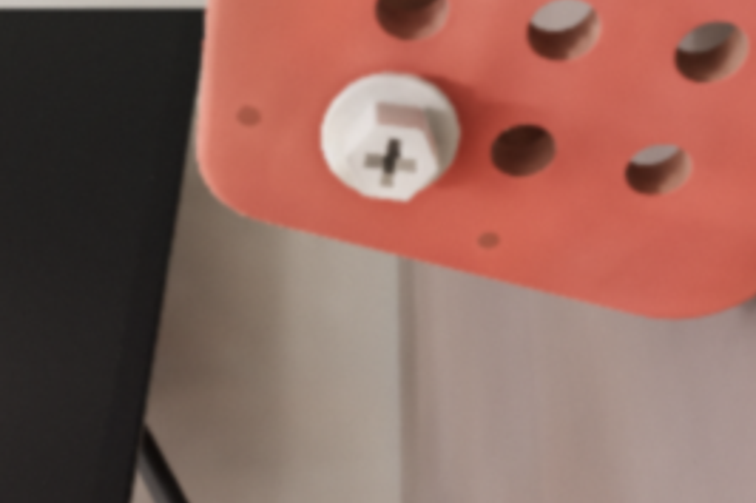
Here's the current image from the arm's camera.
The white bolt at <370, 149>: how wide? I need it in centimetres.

3.3cm.

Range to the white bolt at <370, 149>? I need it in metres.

0.282m.

